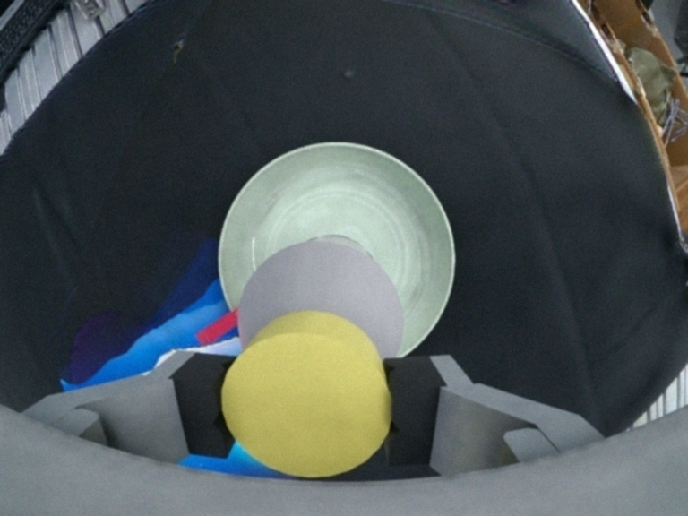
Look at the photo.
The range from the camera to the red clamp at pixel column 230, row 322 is 26.4 centimeters.
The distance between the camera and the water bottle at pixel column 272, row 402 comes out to 5.7 centimeters.
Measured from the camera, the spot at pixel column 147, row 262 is 30.4 centimeters away.
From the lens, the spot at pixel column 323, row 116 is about 28.8 centimeters away.
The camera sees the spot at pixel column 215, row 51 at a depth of 27.9 centimeters.
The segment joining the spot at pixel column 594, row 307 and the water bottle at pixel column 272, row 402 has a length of 39.1 centimeters.
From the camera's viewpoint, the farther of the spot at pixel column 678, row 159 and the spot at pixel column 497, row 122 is the spot at pixel column 678, row 159.
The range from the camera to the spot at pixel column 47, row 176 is 29.2 centimeters.
